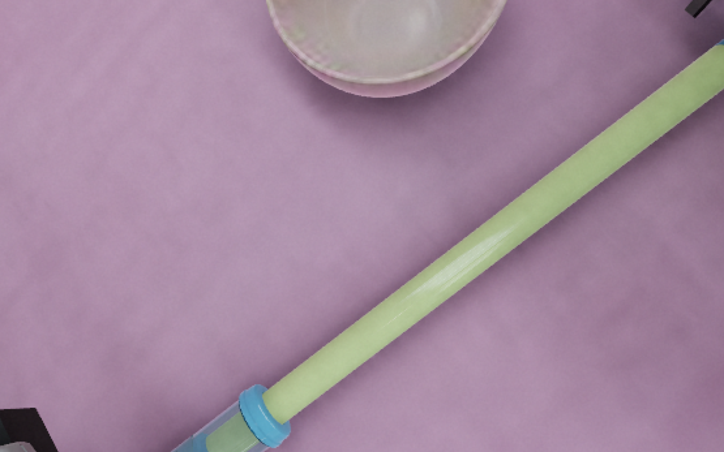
The depth of pixel (178, 448) is 270 mm.
From the viewpoint of this photo, pixel (308, 8) is 302 mm away.
Along the camera's viewing axis, pixel (394, 33) is 310 mm out.
The image puts pixel (471, 18) at a depth of 293 mm.
The range from the camera to pixel (281, 391) is 268 mm.
Measured from the camera, pixel (397, 48) is 308 mm away.
The segment joining pixel (308, 8) and pixel (351, 360) has a length of 198 mm.
The depth of pixel (351, 360) is 268 mm.
